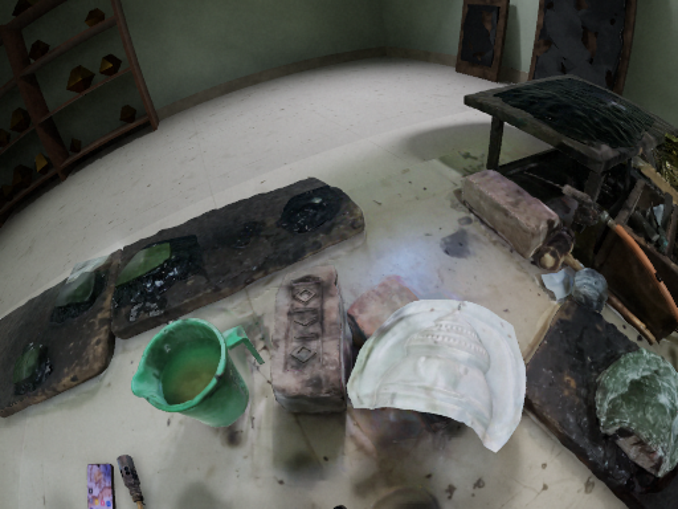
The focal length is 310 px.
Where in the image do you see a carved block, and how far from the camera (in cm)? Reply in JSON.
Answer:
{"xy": [306, 308], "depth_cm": 49.7}

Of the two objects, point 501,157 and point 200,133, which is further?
point 200,133

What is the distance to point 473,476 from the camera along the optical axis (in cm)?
32.5

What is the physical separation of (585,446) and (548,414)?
0.085m

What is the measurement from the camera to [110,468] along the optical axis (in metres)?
0.350

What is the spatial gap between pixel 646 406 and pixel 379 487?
40.7cm

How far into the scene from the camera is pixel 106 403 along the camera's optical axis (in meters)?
0.458

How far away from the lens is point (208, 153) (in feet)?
4.264

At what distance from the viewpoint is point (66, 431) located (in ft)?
1.314

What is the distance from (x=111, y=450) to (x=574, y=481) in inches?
31.32

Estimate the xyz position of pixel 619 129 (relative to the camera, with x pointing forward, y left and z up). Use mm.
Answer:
(479, -686, 307)

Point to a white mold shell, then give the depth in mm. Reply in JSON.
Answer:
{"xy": [427, 357], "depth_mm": 354}

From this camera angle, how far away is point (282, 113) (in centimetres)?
155.6

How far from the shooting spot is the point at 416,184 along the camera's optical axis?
851 mm

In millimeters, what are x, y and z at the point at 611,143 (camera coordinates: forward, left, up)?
(459, -608, 247)

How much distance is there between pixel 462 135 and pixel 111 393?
136.8cm

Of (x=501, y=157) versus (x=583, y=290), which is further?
(x=501, y=157)

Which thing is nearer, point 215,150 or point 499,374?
point 499,374

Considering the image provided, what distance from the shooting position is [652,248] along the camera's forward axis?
0.355m
